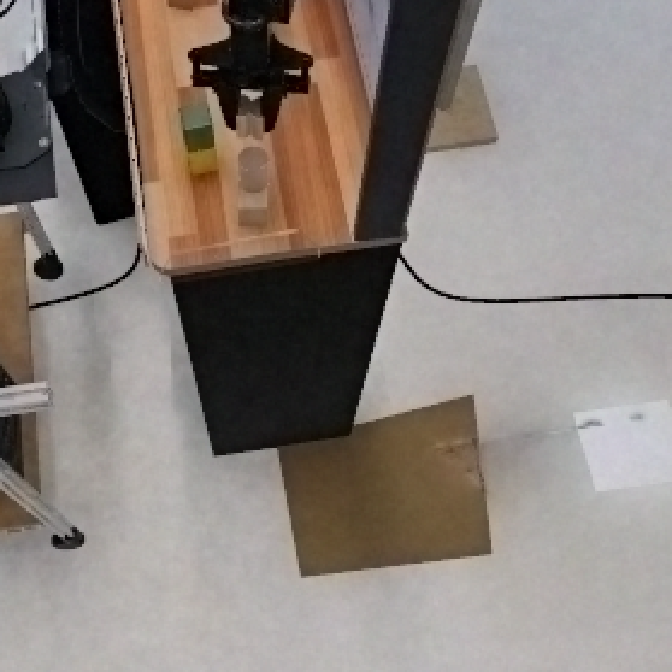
how far apart the spot at pixel (225, 391) and the spot at pixel (273, 193)
In cm, please.
Answer: Approx. 31.0 cm
From the spot at pixel (169, 49), how far is the spot at pixel (42, 273) (cm)?
Answer: Approx. 60.0 cm
What depth does the camera see the spot at pixel (270, 336) at (cm)?
Answer: Approx. 87.5 cm
Could you tell me how far apart the spot at pixel (104, 177) and the spot at pixel (42, 152) really are (cm)?
Answer: Approx. 60.3 cm
How far off is the spot at pixel (273, 193) from whoever took this picture (cm)?
Answer: Approx. 77.2 cm
how much behind the spot at pixel (225, 391) is the spot at pixel (42, 273)
In cm, please.
Answer: Approx. 32.7 cm
The spot at pixel (104, 177) and the spot at pixel (169, 49): which of them is farther from the lens?
Answer: The spot at pixel (104, 177)
Depth of the spot at pixel (42, 152) from the viewer (cm)?
Answer: Approx. 72.7 cm
